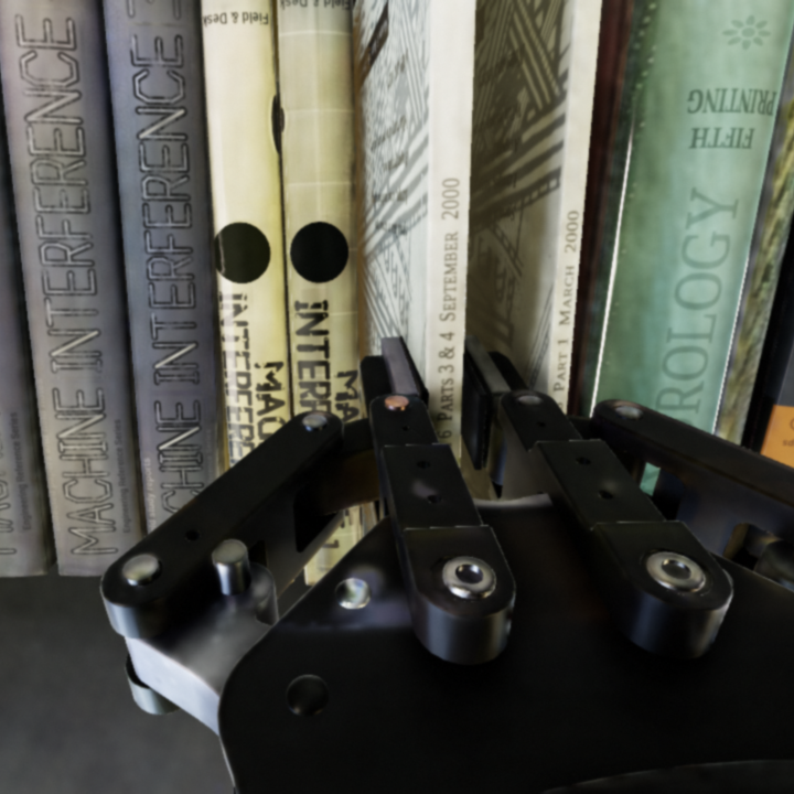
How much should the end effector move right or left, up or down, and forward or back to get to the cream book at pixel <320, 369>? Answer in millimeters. left by 31 millimeters, down by 33 millimeters, forward by 64 millimeters
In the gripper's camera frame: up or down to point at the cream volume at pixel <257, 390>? down
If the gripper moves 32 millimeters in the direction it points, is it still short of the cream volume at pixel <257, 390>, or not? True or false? true
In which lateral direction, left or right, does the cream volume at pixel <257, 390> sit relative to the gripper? left
